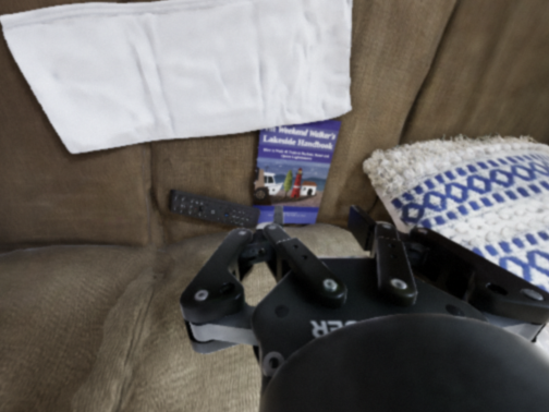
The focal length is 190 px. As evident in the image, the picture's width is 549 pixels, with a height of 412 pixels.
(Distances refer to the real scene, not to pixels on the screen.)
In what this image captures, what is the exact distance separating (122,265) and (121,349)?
0.14 metres

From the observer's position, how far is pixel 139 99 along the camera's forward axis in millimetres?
307

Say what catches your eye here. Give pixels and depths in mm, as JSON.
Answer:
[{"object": "purple book", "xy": [277, 177], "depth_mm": 389}, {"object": "white towel", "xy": [220, 53], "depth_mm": 293}, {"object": "remote control", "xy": [195, 205], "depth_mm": 373}]

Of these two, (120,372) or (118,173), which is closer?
(120,372)

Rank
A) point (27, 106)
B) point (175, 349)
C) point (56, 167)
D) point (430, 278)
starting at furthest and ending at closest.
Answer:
point (56, 167) → point (27, 106) → point (175, 349) → point (430, 278)

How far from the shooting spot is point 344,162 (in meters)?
0.41

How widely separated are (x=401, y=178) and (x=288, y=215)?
0.23 meters

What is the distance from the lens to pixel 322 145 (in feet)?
1.24

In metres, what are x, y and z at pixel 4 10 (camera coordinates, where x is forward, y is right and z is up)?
(0.242, -0.338, 0.245)

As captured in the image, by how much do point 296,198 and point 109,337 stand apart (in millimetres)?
378

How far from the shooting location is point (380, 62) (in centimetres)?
34.1

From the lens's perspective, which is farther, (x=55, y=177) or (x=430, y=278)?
(x=55, y=177)

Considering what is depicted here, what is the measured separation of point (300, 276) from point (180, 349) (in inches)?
10.76

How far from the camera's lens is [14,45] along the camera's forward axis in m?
0.24

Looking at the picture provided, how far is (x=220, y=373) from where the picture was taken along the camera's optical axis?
0.751 feet

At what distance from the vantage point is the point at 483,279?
0.08m

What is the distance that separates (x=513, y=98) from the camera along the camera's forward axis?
41.2 centimetres

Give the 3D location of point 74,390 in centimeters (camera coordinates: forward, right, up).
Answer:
(23.3, -24.1, -22.3)
